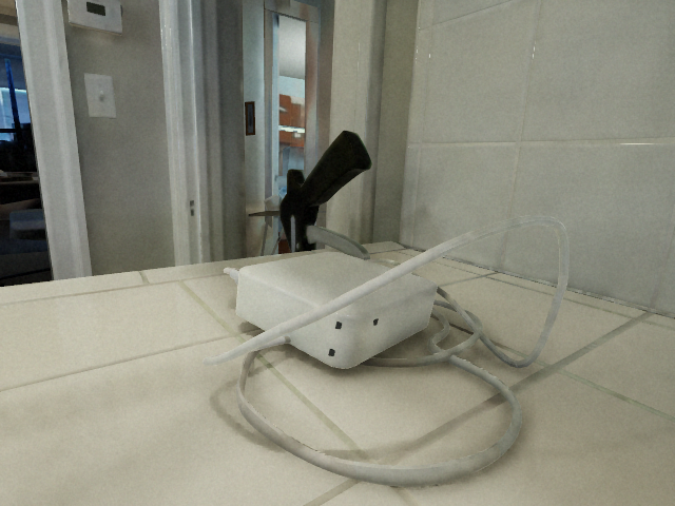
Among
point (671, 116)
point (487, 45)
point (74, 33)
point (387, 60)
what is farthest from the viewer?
point (74, 33)

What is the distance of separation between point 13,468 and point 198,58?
1192 millimetres

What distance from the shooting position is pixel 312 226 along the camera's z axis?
42.2cm

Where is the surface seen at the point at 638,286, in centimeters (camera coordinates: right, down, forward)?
(20.7, 2.3, 26.7)

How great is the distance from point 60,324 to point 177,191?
1049mm

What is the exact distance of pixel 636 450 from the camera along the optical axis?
129 millimetres

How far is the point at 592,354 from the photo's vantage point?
19.6 cm

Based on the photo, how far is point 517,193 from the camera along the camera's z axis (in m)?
0.330

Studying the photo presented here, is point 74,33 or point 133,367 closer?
point 133,367

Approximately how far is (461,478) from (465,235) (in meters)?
0.072

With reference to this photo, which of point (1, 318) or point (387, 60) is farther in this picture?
point (387, 60)

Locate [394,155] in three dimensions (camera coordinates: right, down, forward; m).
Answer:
(0.067, -0.113, 0.451)

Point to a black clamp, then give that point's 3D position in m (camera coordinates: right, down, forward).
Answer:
(332, 176), at (-0.005, -0.073, 0.372)

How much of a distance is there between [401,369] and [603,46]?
0.873 ft

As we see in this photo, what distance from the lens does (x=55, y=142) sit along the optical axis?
1.017 meters

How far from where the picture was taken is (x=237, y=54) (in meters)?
1.154

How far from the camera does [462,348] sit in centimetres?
18.2

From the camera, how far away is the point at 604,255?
0.282m
